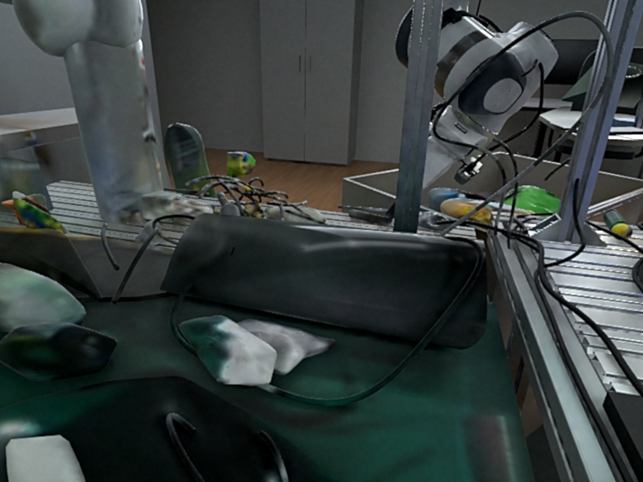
1. Estimate the distance between the camera and the point at column 563, row 176.
134 cm
2. Can you tell if the point at column 641, row 424 is more than 63 cm away from the camera? (Y/N)
N
3. Which object has the greater depth, the point at column 426, row 105 or the point at column 84, row 363?
the point at column 426, row 105
4. The point at column 209, row 436 and the point at column 426, row 105: distance?
38 cm
5. Depth reading at the point at column 612, row 476?
26 cm
